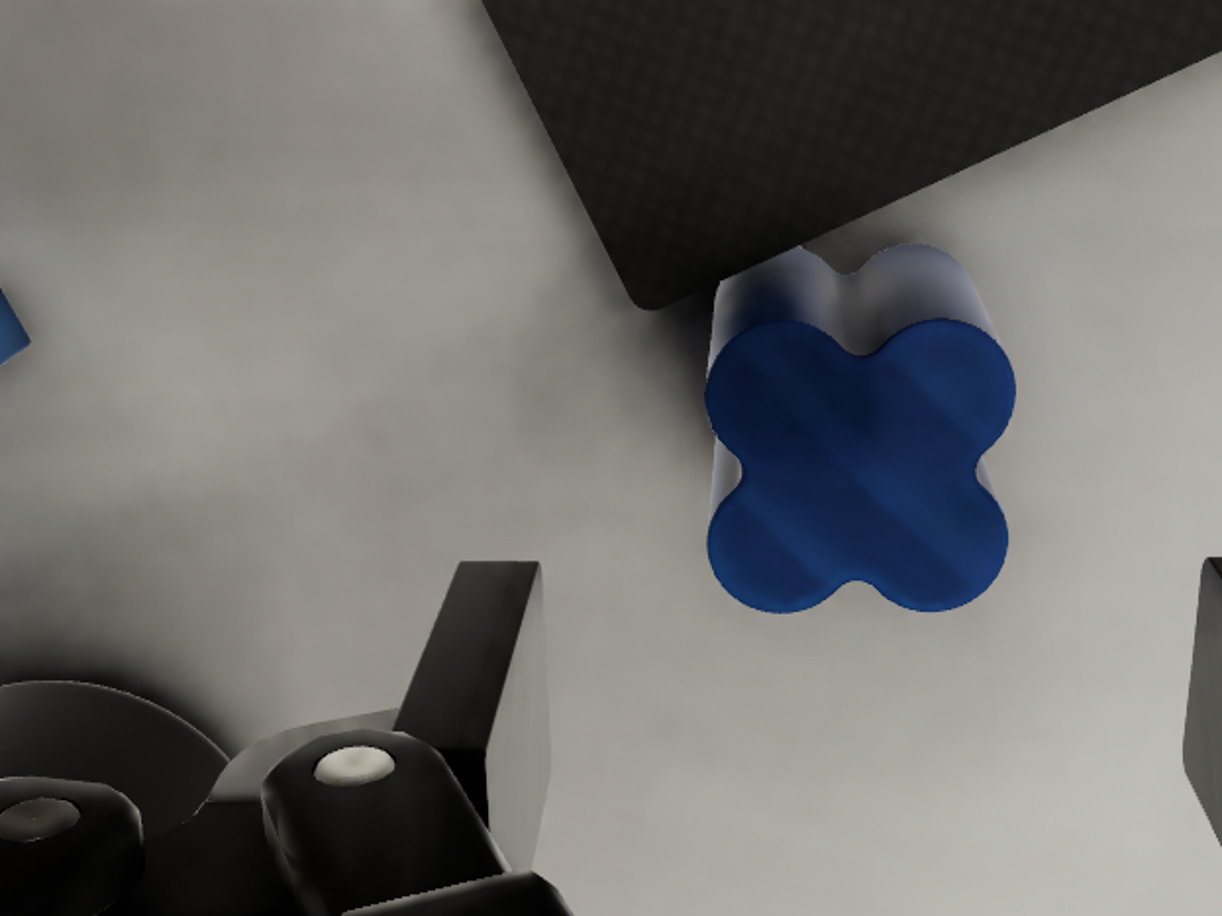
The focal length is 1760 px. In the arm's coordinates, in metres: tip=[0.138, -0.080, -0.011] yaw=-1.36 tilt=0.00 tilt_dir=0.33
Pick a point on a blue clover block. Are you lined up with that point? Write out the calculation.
Blue clover block: pixel (813, 365)
Where the gripper would land: (844, 483)
Offset right in the picture ≈ -0.004 m
Offset up in the picture ≈ 0.014 m
Picture right, in the arm's axes = (cos(yaw), sin(yaw)) = (cos(-1.36), sin(-1.36)) = (0.209, -0.978)
Picture up, in the arm's axes = (-sin(yaw), cos(yaw)) = (0.978, 0.209)
Move = offset right · picture right + offset up · picture up = -0.004 · (0.209, -0.978) + 0.014 · (0.978, 0.209) = (0.013, 0.007) m
Goal = tip + move = (0.138, -0.080) + (0.013, 0.007) = (0.151, -0.073) m
Distance to move = √(0.013² + 0.007²) = 0.015 m
Lined up (within 0.02 m)? 0.015 < 0.02, so yes
